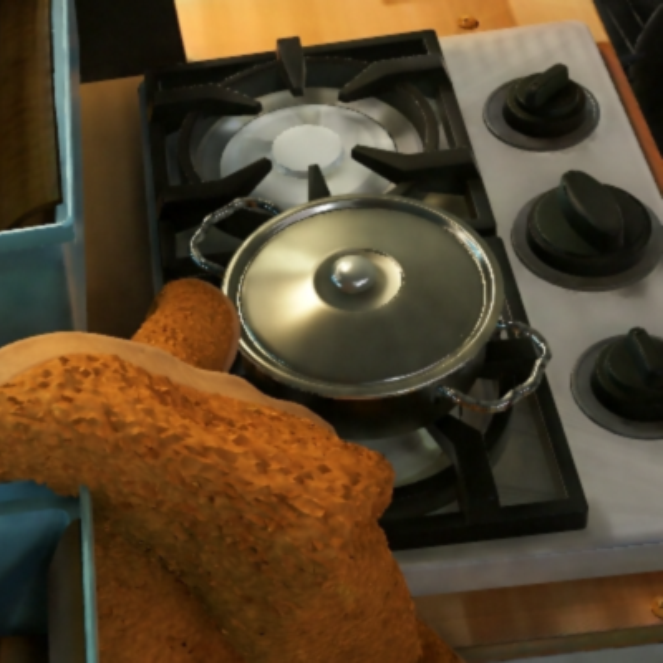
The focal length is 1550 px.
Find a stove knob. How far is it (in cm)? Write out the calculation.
Pixel: (602, 239)
Endpoints: (532, 203), (644, 255)
Apparent size = √((644 - 532)² + (255 - 203)²) = 123 px
Physical size ≈ 4.9 cm
Distance = focal length · physical size / apparent size = 1550 · 4.9 / 123 = 61.7 cm
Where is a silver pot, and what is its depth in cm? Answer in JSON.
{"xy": [329, 408], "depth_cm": 53.5}
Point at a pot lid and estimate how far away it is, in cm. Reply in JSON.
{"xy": [388, 279], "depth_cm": 54.9}
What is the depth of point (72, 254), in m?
0.519
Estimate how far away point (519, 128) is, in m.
0.673
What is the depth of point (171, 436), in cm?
36.6
